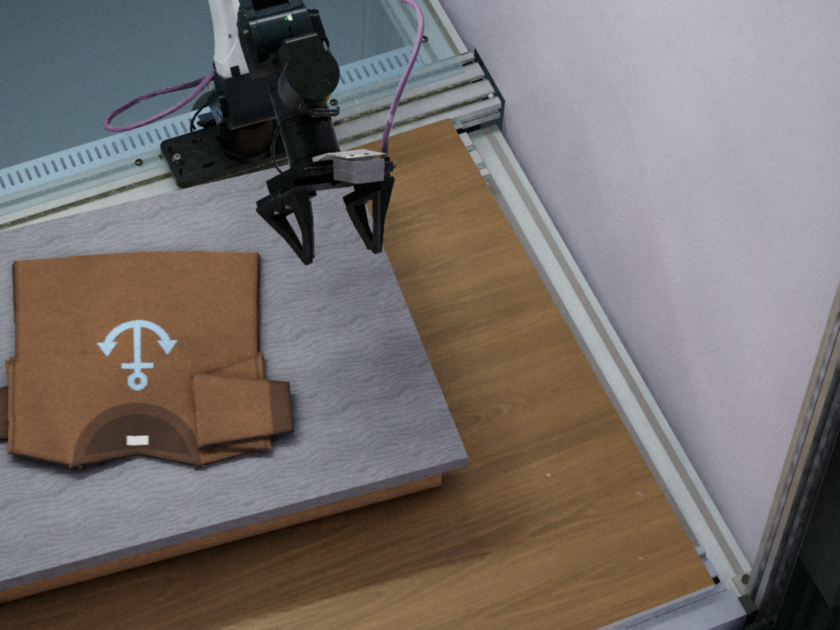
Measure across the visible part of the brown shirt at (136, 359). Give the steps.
Actual size ≈ 27.7 cm
Edges: (9, 359), (263, 359)
Apparent size = 263 - 9 = 254 px
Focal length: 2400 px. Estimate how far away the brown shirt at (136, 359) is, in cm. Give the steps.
Distance = focal length · actual size / apparent size = 2400 · 27.7 / 254 = 261.7 cm
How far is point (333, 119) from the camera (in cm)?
296.0
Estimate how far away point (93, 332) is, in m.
2.648
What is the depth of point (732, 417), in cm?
258.7
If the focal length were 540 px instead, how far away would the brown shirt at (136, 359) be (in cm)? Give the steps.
Distance = focal length · actual size / apparent size = 540 · 27.7 / 254 = 58.9 cm
